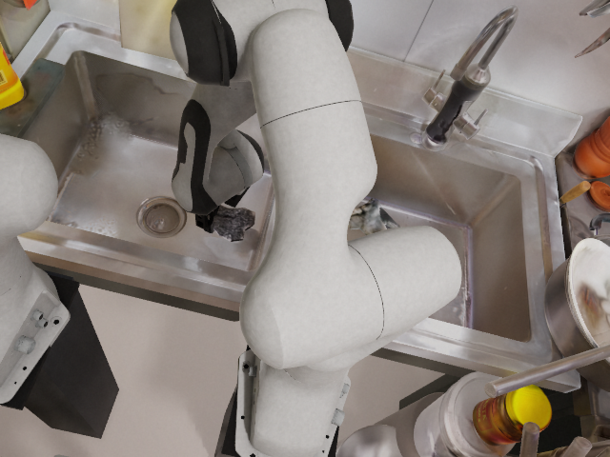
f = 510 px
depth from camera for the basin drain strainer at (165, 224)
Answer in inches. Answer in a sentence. It's roughly 48.5 inches from the lens.
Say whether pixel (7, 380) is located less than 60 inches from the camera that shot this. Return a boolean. True
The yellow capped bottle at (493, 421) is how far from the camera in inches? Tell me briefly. 38.1 inches or so.
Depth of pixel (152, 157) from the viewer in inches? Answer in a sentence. Pixel (152, 157) sits about 49.9 inches away.
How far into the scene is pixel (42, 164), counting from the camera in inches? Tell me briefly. About 20.3 inches.
